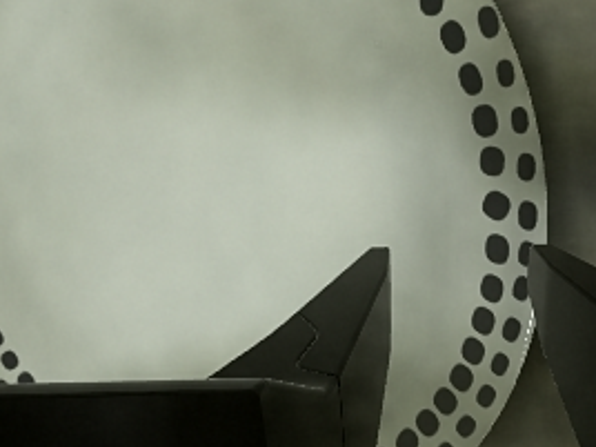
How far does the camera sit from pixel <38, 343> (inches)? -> 10.2
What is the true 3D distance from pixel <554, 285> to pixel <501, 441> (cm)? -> 10.7
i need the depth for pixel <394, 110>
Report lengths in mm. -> 156
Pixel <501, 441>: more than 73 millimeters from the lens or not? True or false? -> true
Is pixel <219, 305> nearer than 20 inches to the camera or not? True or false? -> true
